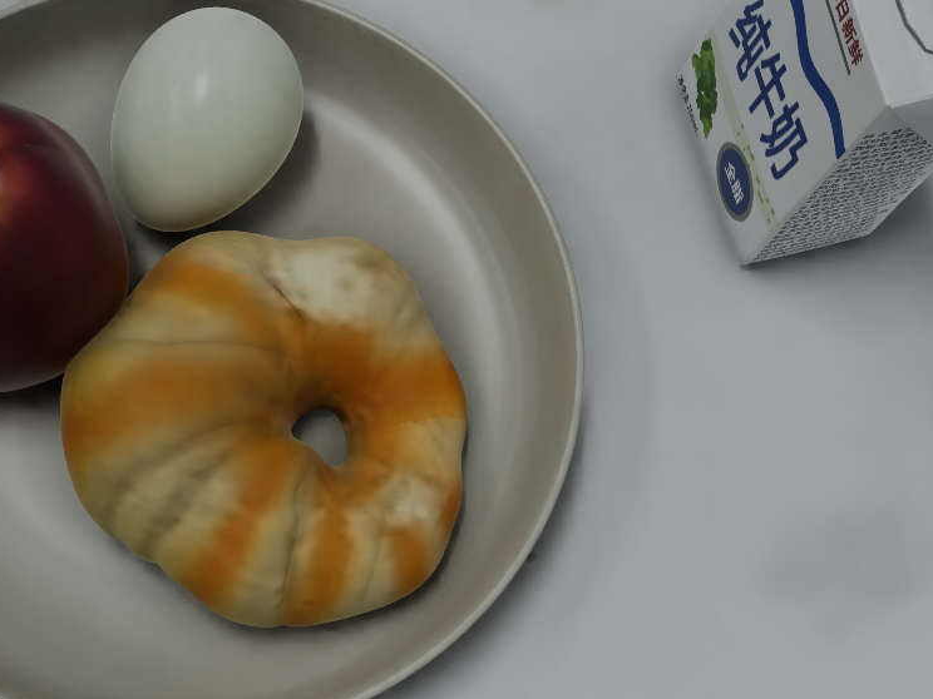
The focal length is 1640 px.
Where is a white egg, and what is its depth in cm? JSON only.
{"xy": [186, 119], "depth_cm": 41.9}
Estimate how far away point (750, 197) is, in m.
0.457
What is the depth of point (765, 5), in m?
0.423
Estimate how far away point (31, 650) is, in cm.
42.7
